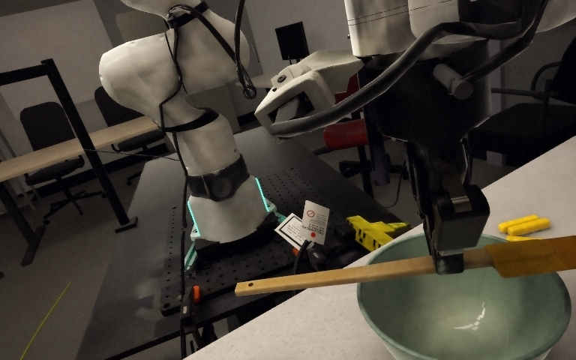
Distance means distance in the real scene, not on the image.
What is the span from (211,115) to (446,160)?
1.638 ft

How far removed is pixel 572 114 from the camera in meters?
1.775

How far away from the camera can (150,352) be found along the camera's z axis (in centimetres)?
168.6

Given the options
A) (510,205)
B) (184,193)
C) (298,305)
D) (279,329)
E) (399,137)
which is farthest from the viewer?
(184,193)

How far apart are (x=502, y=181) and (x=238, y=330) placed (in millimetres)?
492

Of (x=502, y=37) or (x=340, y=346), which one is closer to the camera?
(x=502, y=37)

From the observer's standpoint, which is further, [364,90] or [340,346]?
[340,346]

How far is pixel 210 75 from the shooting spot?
0.608 metres

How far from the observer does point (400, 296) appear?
15.25 inches

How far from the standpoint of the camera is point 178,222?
3.021 feet

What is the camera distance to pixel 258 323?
0.455m

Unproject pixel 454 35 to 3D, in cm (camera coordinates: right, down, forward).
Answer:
(8.2, -7.1, 17.8)

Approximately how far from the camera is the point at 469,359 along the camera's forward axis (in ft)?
1.100

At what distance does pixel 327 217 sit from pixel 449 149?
42.7cm

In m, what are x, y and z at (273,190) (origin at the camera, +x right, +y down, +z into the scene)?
(-0.039, 0.027, 0.963)

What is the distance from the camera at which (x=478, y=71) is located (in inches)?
6.34

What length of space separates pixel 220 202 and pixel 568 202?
1.821 ft
